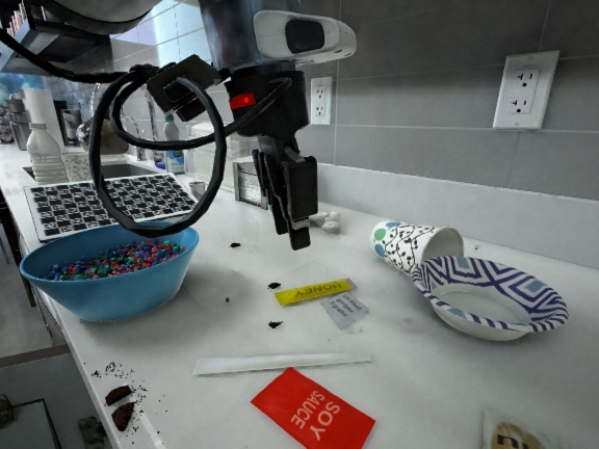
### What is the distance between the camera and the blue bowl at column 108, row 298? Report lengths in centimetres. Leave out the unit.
30.8

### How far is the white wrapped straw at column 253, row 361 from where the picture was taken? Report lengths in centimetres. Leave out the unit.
26.9

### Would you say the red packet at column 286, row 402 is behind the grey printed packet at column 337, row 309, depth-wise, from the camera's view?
No

